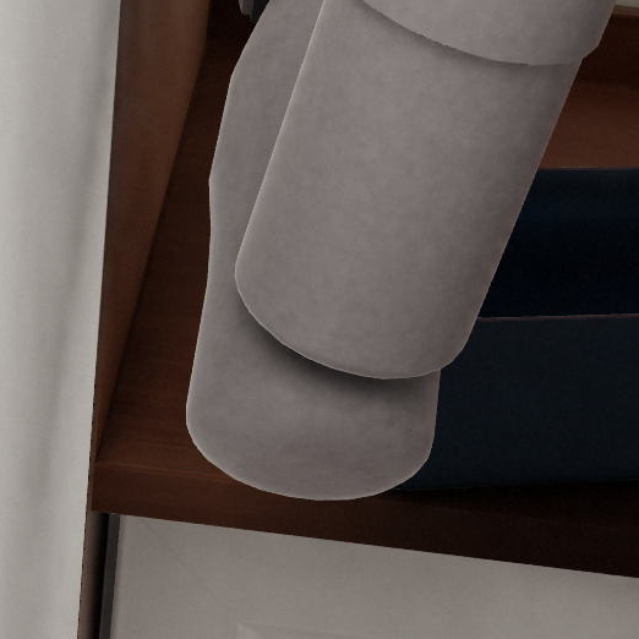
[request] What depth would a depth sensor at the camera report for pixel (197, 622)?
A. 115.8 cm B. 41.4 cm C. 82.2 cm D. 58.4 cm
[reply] A. 115.8 cm
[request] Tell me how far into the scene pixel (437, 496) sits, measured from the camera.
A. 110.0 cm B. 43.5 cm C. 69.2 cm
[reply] A. 110.0 cm
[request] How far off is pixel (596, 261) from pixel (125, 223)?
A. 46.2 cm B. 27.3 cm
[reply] B. 27.3 cm
